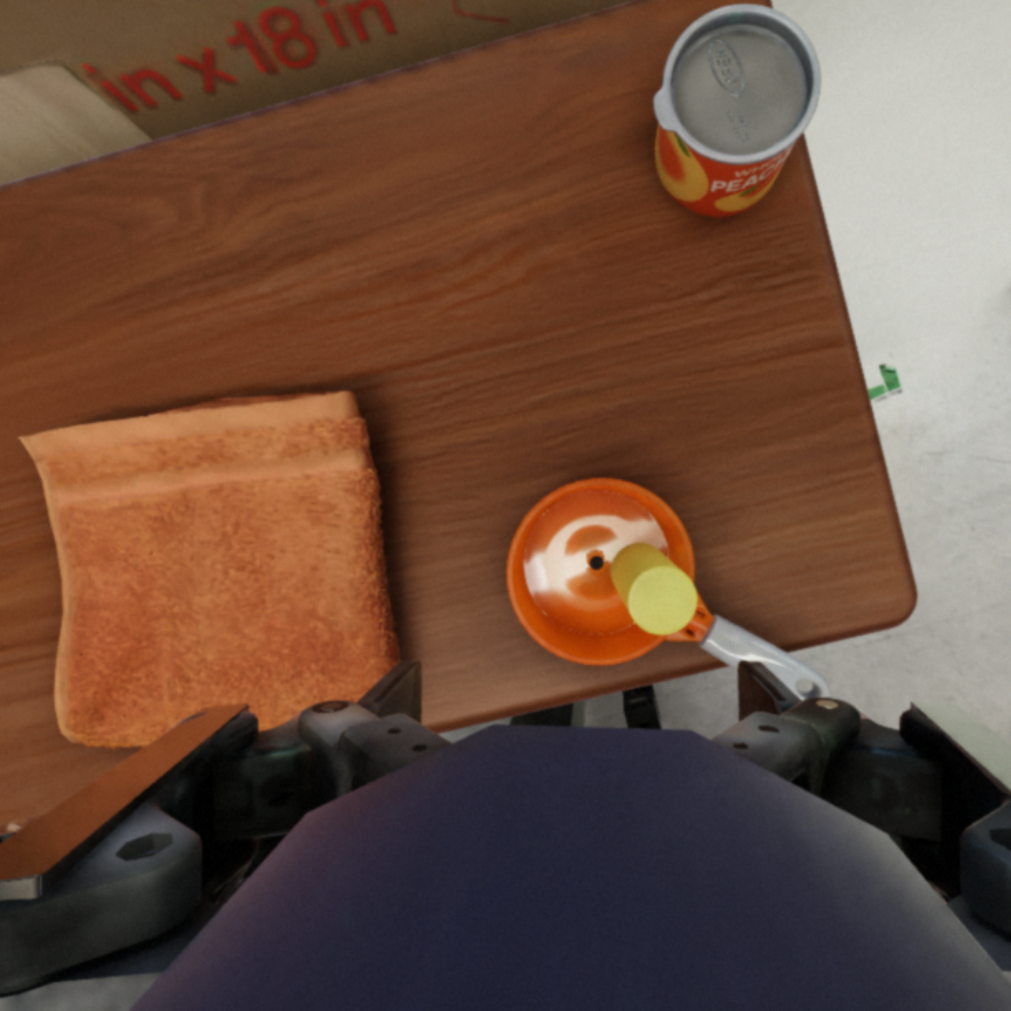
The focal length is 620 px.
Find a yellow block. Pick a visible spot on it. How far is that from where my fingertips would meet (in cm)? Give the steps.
Where the fingertips would meet: at (579, 687), depth ≈ 18.1 cm
Yellow block: at (665, 605), depth ≈ 25.9 cm
Ahead = object depth − fingertip depth = 25.9 − 18.1 = 7.8 cm
Right of the fingertips ≈ 3.6 cm
Down from the fingertips ≈ -0.9 cm
Straight-line distance = √(ahead² + right² + down²) = √(7.8² + 3.6² + (-0.9)²) = 8.6 cm
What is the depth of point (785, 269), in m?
0.316
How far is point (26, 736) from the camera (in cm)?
34.0
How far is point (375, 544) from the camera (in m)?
0.304
